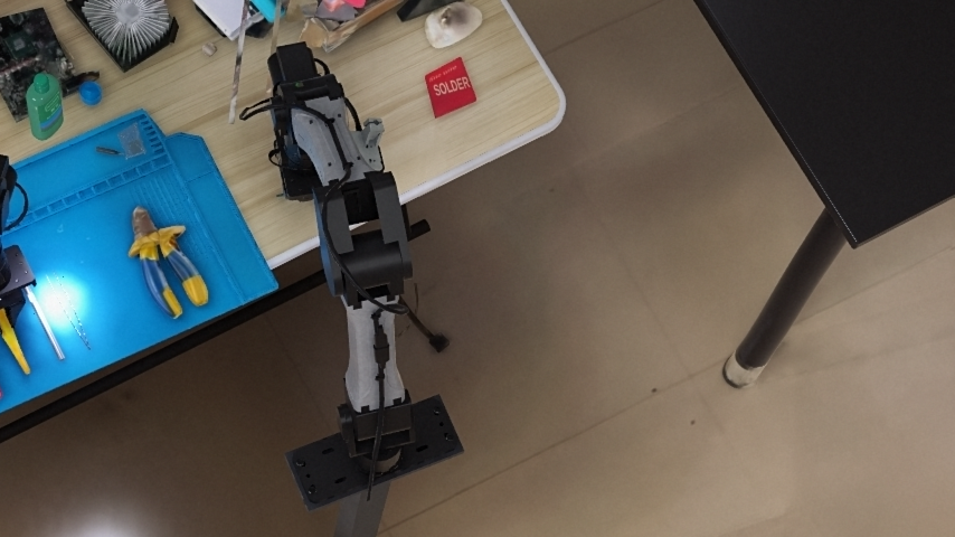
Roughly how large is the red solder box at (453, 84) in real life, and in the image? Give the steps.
True size ≈ 5.8 cm
Edges: (429, 94), (469, 79)
Size in pixels = sqrt((469 - 429)^2 + (94 - 79)^2) = 43 px
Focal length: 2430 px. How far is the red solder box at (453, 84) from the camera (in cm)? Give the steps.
Distance = focal length * true size / size in pixels = 2430 * 5.8 / 43 = 327.8 cm
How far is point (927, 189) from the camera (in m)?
3.18
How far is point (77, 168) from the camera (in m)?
3.13
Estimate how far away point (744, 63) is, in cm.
322.0
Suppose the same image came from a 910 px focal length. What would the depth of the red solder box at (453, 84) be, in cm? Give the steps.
Distance = focal length * true size / size in pixels = 910 * 5.8 / 43 = 122.7 cm
